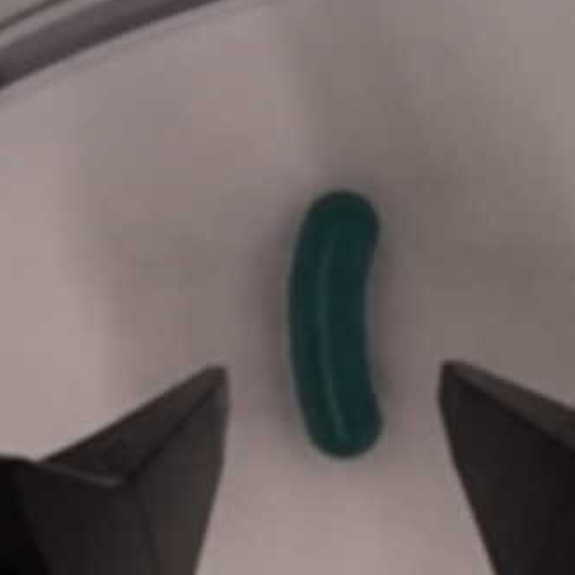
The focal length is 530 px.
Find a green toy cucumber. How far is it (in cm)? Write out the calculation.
Location: (320, 327)
Endpoints: (332, 189), (335, 459)
Size in the image = sqrt((335 - 332)^2 + (459 - 189)^2) = 270 px
Physical size ≈ 7.2 cm
Distance = focal length * physical size / size in the image = 530 * 7.2 / 270 = 14.1 cm
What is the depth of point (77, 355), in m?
0.159
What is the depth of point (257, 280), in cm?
15.7
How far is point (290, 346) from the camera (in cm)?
13.8
